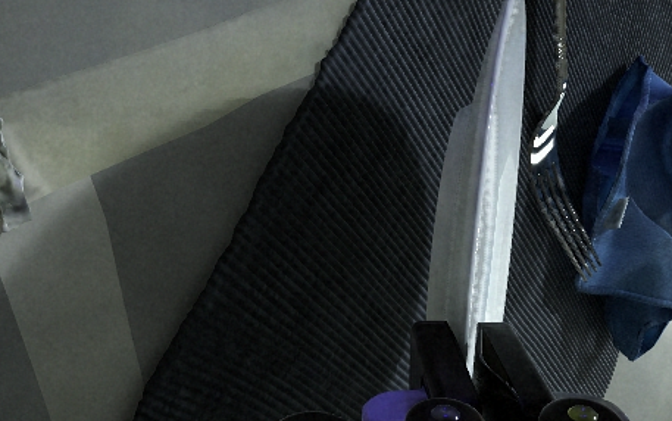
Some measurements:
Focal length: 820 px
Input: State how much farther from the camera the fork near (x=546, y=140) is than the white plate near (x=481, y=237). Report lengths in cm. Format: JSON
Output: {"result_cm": 12}
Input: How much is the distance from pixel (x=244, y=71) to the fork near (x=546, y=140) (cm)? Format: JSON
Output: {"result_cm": 18}
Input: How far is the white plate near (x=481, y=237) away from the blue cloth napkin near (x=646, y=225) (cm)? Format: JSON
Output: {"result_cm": 18}
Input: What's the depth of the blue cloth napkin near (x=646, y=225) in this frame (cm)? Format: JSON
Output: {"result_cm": 38}
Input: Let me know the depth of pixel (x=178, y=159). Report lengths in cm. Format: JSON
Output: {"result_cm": 20}
